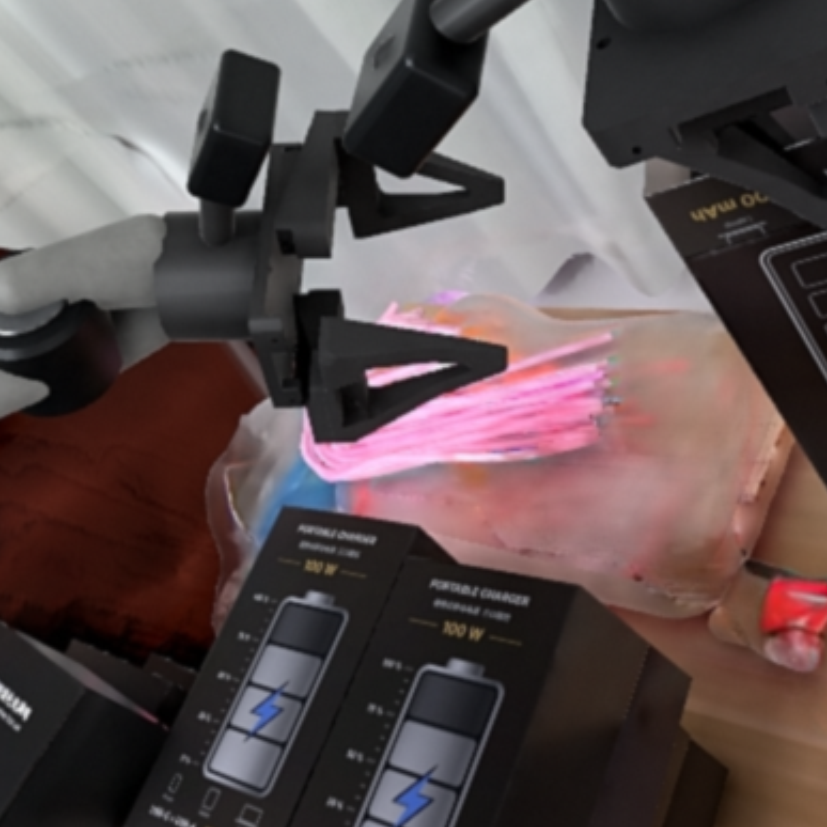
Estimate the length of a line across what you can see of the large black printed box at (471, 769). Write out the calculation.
Physical size ≈ 12.0 cm
Opposite edges: (335, 723), (593, 810)
Apparent size = √((593 − 335)² + (810 − 723)²) = 272 px
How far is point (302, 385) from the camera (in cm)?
51.4
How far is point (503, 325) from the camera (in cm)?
90.2
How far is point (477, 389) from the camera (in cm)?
87.3
